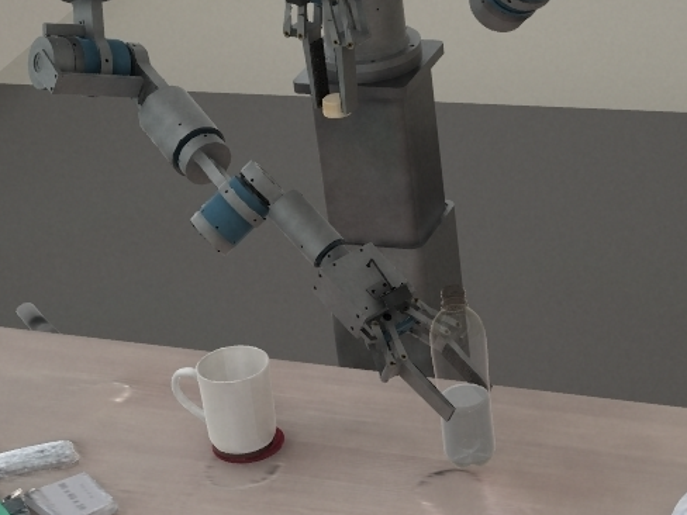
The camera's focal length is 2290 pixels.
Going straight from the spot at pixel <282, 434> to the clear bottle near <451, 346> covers 0.3 m.
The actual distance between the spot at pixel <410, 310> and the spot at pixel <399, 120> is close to 0.3 m.
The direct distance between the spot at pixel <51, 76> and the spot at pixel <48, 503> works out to 0.5 m.
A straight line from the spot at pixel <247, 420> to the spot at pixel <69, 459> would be 0.2 m long.
